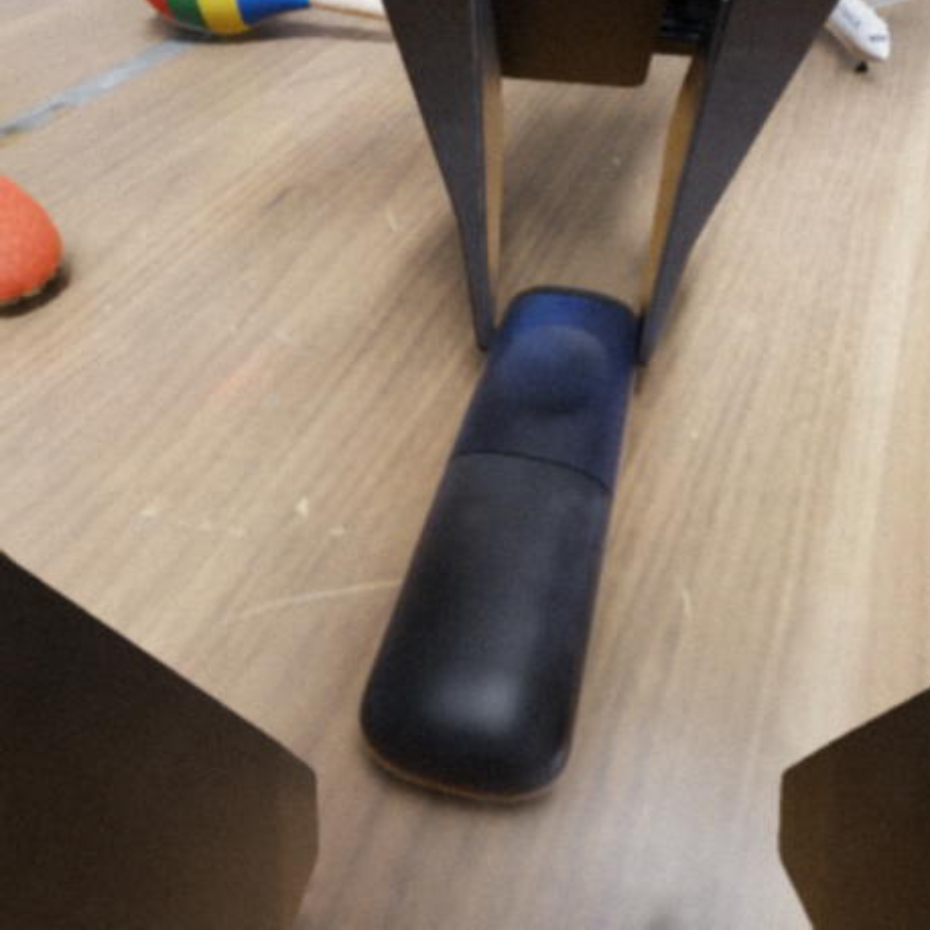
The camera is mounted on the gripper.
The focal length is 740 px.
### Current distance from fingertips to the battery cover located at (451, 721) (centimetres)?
4.0 cm

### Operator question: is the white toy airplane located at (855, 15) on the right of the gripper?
yes

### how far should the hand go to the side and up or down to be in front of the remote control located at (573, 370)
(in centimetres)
right by 1.0 cm, then up by 4.9 cm

